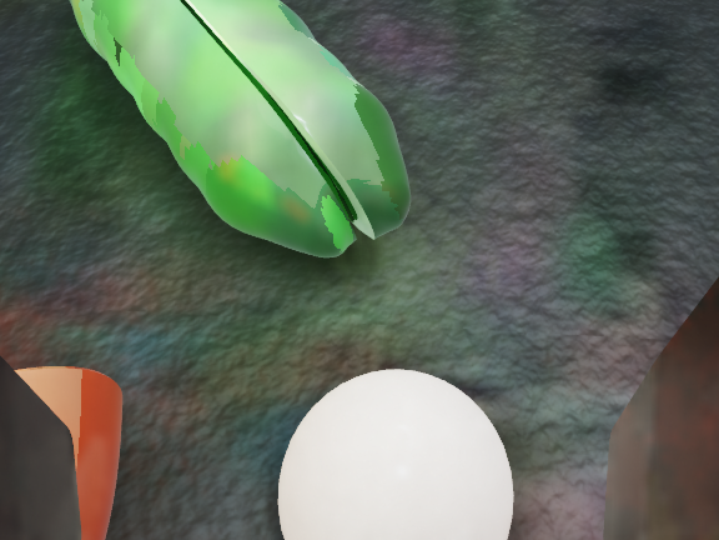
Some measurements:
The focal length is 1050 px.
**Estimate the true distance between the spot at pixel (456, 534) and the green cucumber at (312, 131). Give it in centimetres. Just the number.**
7

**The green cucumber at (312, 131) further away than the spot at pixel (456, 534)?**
Yes.

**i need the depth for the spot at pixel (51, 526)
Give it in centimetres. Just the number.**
9

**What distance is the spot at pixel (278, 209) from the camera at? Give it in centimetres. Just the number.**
17

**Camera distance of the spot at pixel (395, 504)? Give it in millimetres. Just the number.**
140

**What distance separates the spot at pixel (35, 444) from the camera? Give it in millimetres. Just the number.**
84

